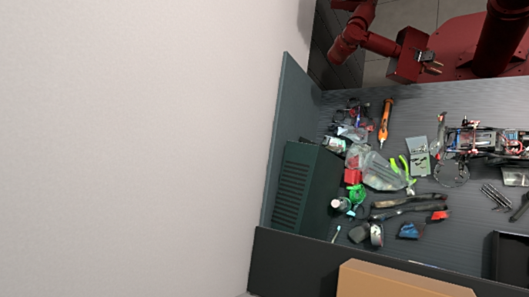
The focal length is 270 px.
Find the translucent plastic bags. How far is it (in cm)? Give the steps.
Position in the image: (383, 174)
Endpoints: (377, 189), (393, 165)
Apparent size = sqrt((393 - 377)^2 + (189 - 165)^2) = 29 px
Real size: about 9.5 cm
Distance = focal length * real size / apparent size = 270 * 9.5 / 29 = 88.4 cm
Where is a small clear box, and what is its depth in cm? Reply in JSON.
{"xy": [514, 177], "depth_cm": 74.7}
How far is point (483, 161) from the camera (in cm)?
79.3
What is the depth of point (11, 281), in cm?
32.5
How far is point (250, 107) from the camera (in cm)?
72.4
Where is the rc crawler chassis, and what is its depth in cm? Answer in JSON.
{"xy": [470, 138], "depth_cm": 68.8}
